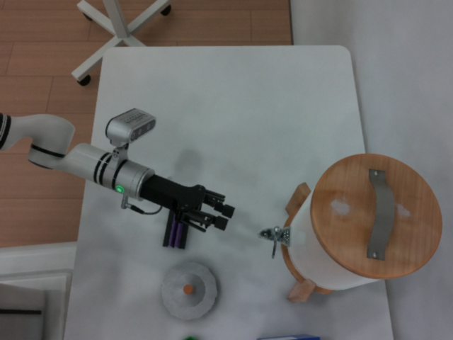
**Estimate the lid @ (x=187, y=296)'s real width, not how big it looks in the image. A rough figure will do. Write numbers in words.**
Ten centimetres.

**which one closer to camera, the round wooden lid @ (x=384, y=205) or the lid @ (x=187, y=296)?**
The round wooden lid.

